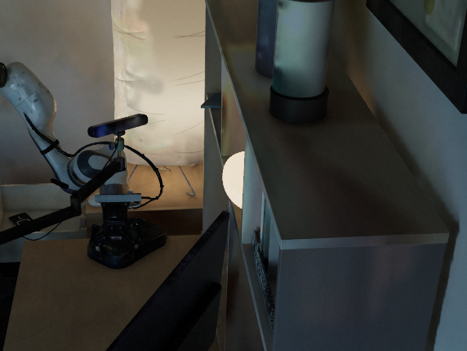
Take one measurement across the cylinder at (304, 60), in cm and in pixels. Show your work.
Physical size: about 9.4 cm
Edge pixels: (273, 58), (327, 62)
Size in the image = sqrt((327 - 273)^2 + (62 - 58)^2) = 54 px
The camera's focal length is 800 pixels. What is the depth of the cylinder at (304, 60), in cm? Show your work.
Distance = focal length * physical size / size in the image = 800 * 9.4 / 54 = 139.3 cm
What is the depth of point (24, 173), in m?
3.384
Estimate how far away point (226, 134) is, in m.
1.903
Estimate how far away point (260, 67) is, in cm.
164.5
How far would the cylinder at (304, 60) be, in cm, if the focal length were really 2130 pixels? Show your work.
Distance = focal length * physical size / size in the image = 2130 * 9.4 / 54 = 370.8 cm
